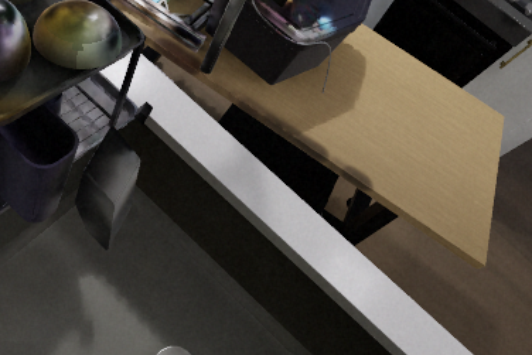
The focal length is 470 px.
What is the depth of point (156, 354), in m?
0.865
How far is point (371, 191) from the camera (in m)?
1.159
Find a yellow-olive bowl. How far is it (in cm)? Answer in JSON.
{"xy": [84, 41], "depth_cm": 53.0}
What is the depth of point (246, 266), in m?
0.918
